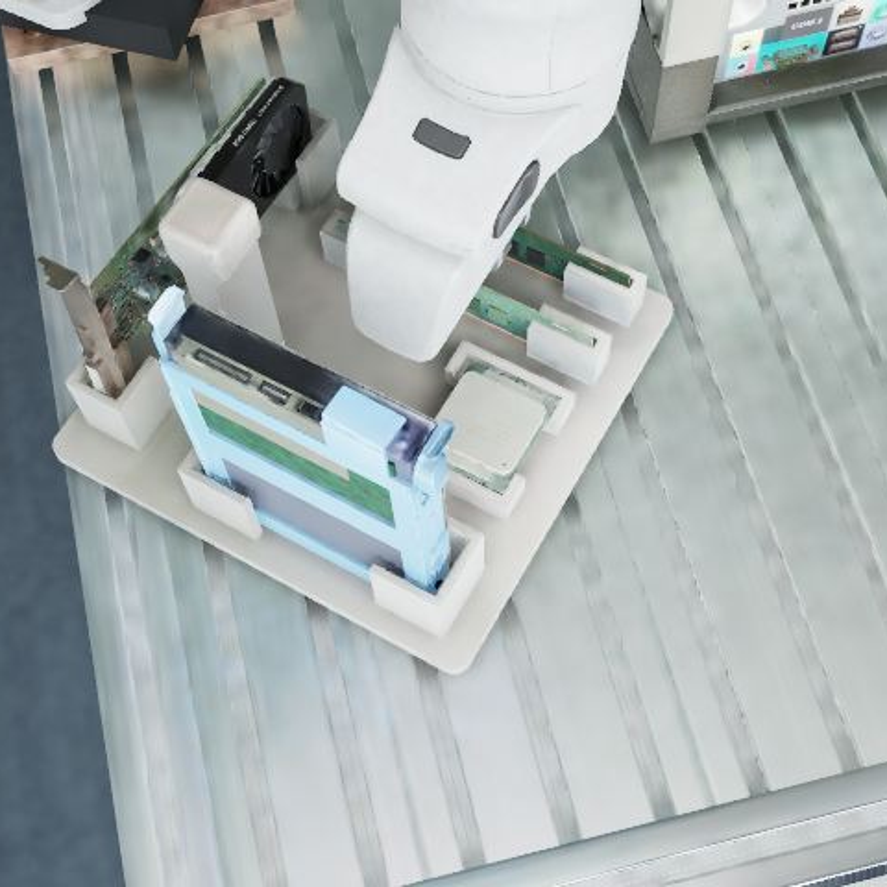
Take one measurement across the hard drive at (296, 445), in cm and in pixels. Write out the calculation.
True size ~ 11.8 cm
Endpoints: (166, 381), (446, 519)
Size in pixels = sqrt((446 - 166)**2 + (519 - 381)**2) = 312 px
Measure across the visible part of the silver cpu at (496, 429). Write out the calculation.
True size ~ 4.3 cm
Endpoints: (447, 401), (530, 450)
Size in pixels = sqrt((530 - 447)**2 + (450 - 401)**2) = 96 px
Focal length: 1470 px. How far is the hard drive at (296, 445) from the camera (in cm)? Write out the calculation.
Depth = focal length * true size / size in pixels = 1470 * 11.8 / 312 = 55.6 cm
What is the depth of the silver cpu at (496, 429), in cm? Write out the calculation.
Depth = focal length * true size / size in pixels = 1470 * 4.3 / 96 = 65.8 cm
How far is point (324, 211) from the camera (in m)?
0.727
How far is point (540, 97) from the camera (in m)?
0.533
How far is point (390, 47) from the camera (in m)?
0.554
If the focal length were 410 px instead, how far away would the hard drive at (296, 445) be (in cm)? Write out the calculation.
Depth = focal length * true size / size in pixels = 410 * 11.8 / 312 = 15.5 cm
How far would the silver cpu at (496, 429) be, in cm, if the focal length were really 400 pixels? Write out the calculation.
Depth = focal length * true size / size in pixels = 400 * 4.3 / 96 = 17.9 cm
